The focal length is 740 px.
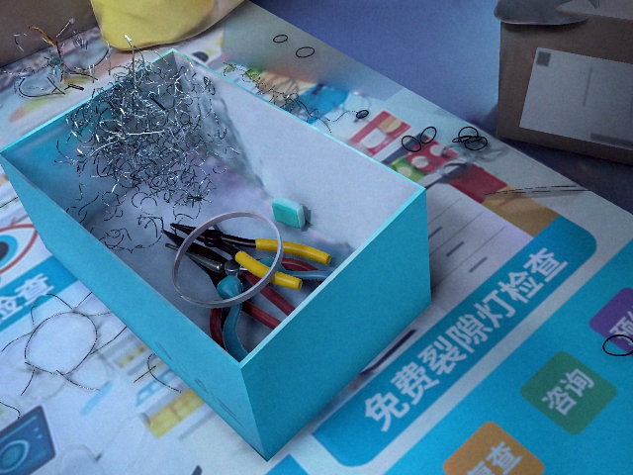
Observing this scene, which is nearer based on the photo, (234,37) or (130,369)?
(130,369)

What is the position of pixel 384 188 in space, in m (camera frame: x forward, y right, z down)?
(0.496, 0.045, -0.033)

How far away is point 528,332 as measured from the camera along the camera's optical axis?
506 millimetres

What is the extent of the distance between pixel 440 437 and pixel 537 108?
0.932ft

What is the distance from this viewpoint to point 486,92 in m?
0.676

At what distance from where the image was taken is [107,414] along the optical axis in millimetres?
506

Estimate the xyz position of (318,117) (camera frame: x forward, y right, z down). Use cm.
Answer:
(68.2, 0.2, -11.0)

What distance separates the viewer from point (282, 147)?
56.0cm

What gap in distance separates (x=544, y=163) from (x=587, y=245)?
0.091 metres

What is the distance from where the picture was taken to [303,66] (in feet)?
2.413

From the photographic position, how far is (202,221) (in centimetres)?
60.8

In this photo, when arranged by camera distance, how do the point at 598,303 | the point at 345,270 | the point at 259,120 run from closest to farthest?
the point at 345,270 → the point at 598,303 → the point at 259,120

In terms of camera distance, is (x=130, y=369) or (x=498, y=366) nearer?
(x=498, y=366)

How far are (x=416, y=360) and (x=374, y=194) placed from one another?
11.6 cm

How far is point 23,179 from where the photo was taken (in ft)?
1.684

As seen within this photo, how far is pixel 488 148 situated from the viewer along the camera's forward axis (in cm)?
62.7

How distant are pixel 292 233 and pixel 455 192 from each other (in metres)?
0.136
